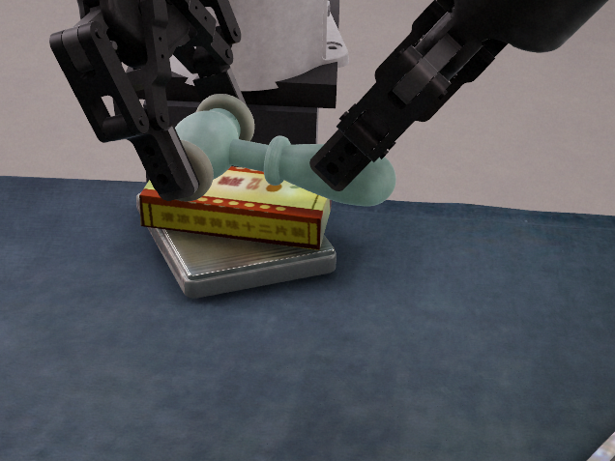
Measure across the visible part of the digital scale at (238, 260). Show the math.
Real span ≈ 10.9 cm
Opposite edges: (166, 262), (334, 270)
Apparent span = √((334 − 166)² + (270 − 262)²) = 168 px
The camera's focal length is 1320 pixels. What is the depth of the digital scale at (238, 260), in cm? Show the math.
Distance = focal length × real span / apparent span = 1320 × 10.9 / 168 = 85.6 cm
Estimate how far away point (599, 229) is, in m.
0.941
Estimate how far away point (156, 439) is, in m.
0.718
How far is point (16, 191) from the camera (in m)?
0.932
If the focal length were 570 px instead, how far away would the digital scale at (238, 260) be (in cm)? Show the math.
Distance = focal length × real span / apparent span = 570 × 10.9 / 168 = 37.0 cm
